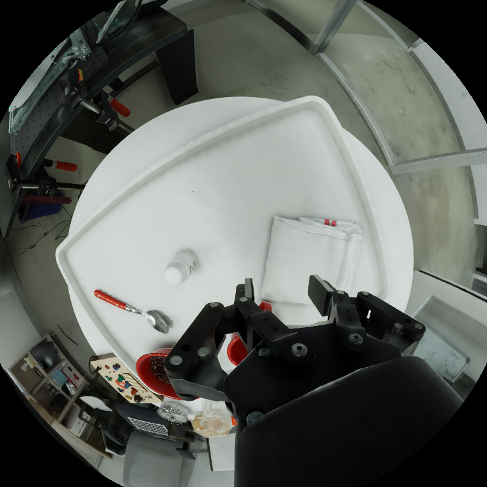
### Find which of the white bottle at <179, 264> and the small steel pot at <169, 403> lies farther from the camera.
small steel pot

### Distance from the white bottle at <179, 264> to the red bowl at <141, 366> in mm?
271

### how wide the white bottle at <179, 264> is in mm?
36

